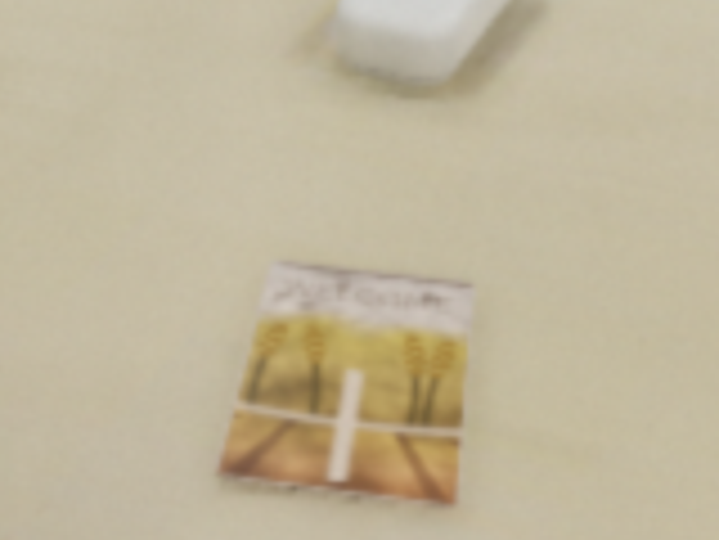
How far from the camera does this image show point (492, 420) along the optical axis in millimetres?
358

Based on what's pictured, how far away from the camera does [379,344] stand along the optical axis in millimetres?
375

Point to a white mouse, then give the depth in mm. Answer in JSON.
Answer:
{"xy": [438, 15], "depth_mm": 478}

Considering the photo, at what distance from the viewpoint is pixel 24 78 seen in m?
0.480

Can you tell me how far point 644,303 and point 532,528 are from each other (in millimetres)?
93

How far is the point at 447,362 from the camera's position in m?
0.371

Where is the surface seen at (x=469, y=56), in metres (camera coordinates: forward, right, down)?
(0.512, 0.036, -0.071)

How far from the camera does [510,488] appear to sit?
1.112 ft

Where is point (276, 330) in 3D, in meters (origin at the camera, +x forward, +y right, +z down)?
(0.376, -0.021, 0.015)

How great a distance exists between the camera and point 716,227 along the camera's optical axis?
43.4 centimetres

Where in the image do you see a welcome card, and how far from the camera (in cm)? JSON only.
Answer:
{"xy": [384, 429], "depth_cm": 34.8}

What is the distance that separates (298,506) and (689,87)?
23.8cm

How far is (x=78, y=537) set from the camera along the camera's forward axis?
1.037ft

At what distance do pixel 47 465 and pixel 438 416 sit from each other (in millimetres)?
91

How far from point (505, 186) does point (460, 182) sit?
1.3 cm

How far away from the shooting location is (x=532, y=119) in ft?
1.570
